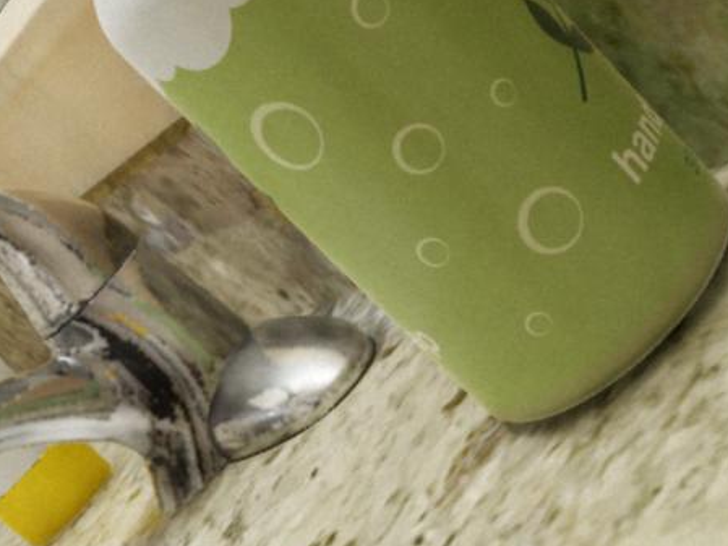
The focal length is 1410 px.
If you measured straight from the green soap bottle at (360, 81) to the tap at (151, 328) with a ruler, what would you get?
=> ~19.6 centimetres
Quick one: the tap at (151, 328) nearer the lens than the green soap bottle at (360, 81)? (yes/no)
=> No
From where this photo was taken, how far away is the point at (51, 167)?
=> ~52.9 centimetres
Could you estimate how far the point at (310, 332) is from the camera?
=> ~41.0 centimetres
